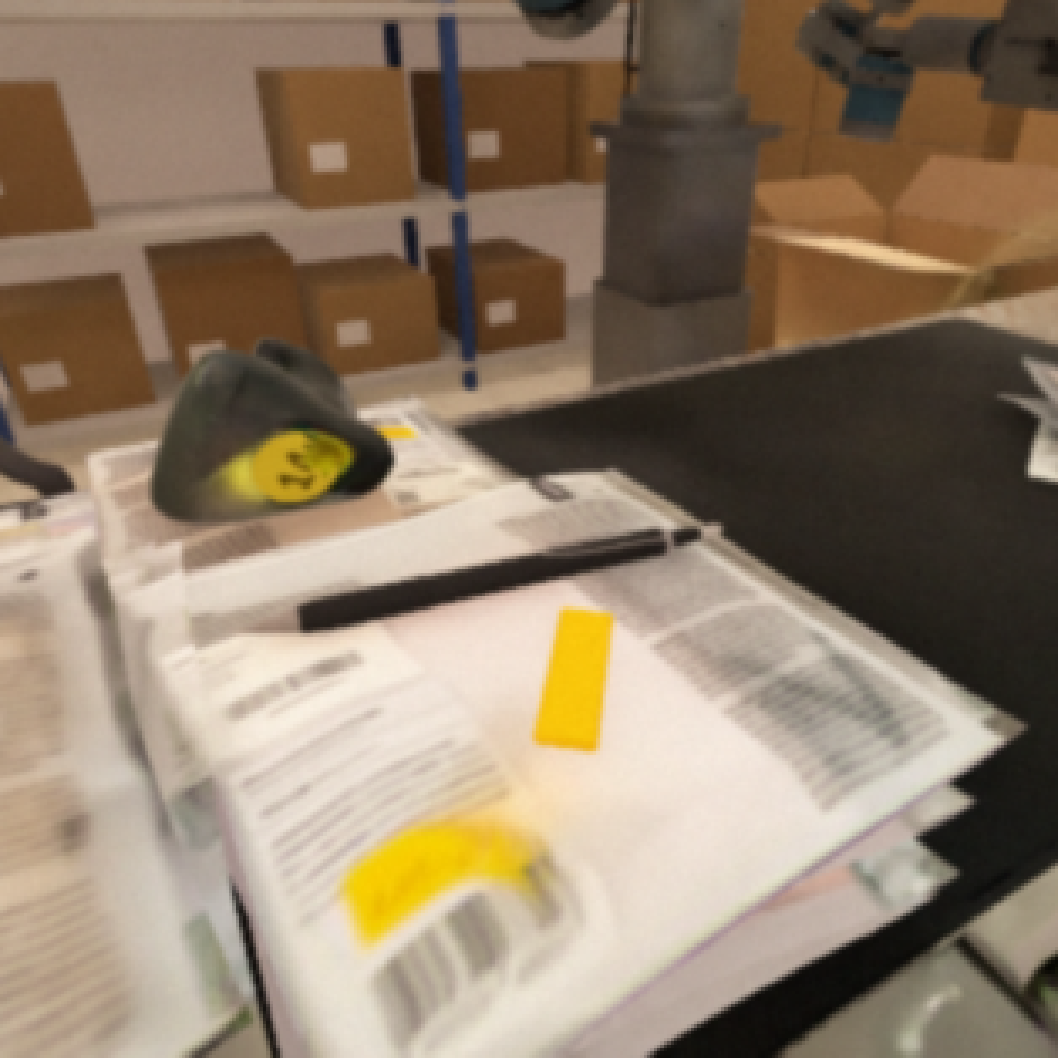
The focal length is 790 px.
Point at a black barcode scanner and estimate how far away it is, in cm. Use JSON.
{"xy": [311, 443], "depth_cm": 29.8}
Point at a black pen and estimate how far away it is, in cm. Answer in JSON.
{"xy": [480, 584], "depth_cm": 22.4}
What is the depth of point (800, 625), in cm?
23.1
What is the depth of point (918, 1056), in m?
0.194
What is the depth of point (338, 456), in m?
0.308
